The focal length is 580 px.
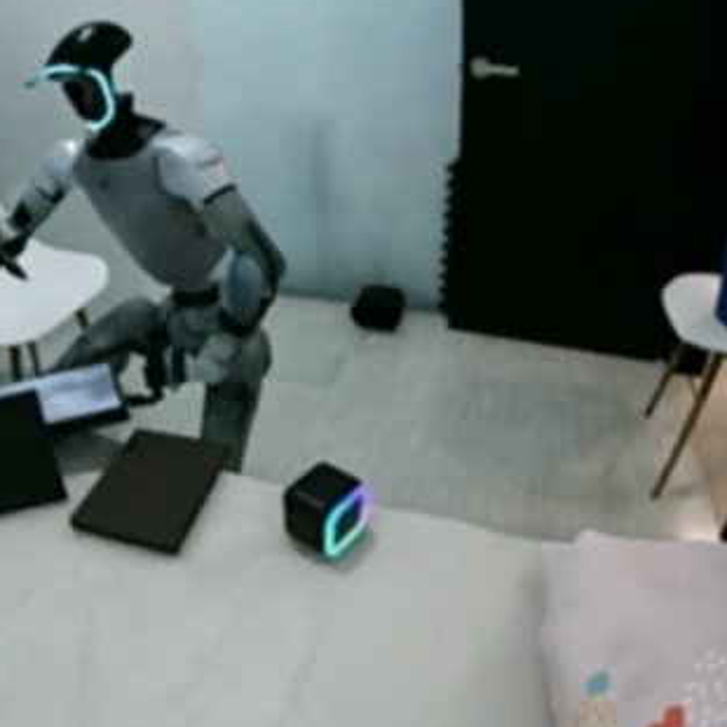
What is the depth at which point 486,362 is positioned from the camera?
6.176 ft

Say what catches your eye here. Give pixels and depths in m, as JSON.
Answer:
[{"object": "monitor", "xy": [15, 458], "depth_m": 0.634}, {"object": "white chair", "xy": [721, 341], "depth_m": 1.108}, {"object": "small speaker", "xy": [336, 507], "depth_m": 0.616}]

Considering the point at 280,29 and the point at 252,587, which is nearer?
the point at 252,587

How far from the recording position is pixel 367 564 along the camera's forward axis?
0.639 metres

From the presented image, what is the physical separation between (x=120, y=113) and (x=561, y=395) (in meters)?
1.443

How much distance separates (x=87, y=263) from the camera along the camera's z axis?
138.9cm

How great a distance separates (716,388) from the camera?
1.777m

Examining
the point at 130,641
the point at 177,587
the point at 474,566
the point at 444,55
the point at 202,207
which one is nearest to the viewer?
the point at 130,641

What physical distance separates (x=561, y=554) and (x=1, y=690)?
59.4 centimetres

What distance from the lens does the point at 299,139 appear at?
1.941 meters

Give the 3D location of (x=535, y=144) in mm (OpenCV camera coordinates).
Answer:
(544, -656, 1655)

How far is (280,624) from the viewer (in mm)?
562

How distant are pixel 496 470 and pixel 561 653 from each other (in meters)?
1.006

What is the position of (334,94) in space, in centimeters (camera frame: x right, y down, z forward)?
(-8.1, -90.6, 183.3)

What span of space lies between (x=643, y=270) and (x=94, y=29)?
1693 millimetres

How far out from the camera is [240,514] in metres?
0.695

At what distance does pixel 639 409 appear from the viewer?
65.44 inches

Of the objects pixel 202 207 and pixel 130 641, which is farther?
pixel 202 207
